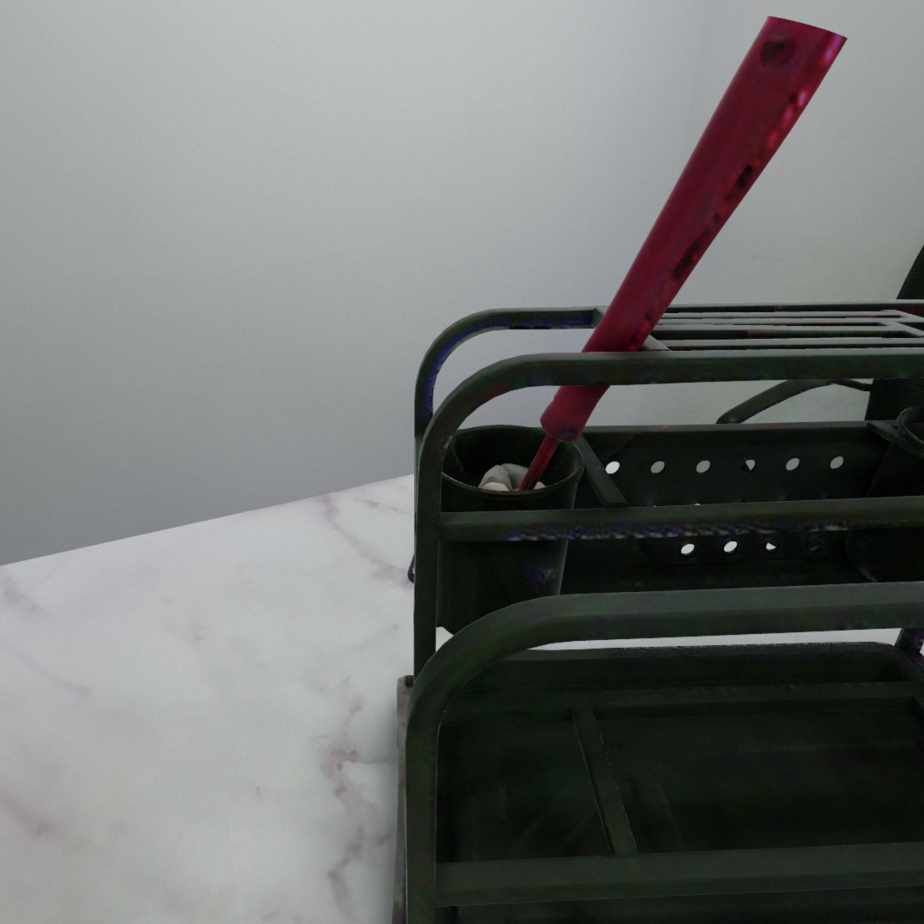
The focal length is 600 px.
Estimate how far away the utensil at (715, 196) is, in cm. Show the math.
Real span: about 2.1 cm
Opposite edges: (680, 175), (736, 208)
Span in pixels = sqrt((736 - 680)^2 + (208 - 175)^2) = 65 px
Depth = focal length * real span / span in pixels = 600 * 2.1 / 65 = 19.4 cm
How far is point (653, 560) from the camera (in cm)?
36.0
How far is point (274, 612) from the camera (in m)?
0.47
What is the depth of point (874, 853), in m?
0.23
